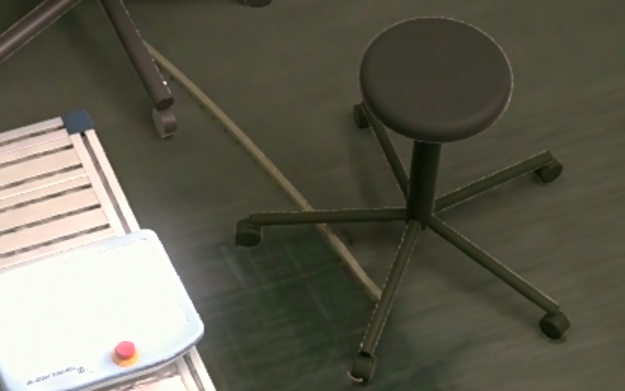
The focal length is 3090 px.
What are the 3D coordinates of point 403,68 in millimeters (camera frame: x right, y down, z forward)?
(153, -212, 5176)

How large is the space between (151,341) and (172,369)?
0.191ft

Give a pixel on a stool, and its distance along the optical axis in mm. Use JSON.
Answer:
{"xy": [446, 94], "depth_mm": 5145}

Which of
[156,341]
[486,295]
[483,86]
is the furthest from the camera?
[486,295]

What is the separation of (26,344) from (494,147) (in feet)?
5.281

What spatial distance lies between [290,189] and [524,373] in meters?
0.562

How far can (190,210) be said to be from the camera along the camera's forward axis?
5590 millimetres

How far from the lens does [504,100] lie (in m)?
5.155

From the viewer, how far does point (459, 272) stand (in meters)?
5.532

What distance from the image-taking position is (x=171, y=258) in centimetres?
552.0

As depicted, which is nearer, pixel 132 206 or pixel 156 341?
pixel 156 341

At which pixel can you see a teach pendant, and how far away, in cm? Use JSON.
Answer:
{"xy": [35, 311], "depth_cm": 435.6}

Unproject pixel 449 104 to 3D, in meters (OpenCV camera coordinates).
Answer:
(0.227, -0.150, 5.131)

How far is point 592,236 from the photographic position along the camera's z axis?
5598 mm

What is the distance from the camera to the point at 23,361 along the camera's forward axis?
4298mm

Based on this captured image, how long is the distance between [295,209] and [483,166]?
36.4 centimetres

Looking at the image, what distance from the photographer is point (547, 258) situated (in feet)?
18.243

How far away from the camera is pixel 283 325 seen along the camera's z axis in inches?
214.18

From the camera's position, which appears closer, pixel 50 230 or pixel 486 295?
pixel 50 230
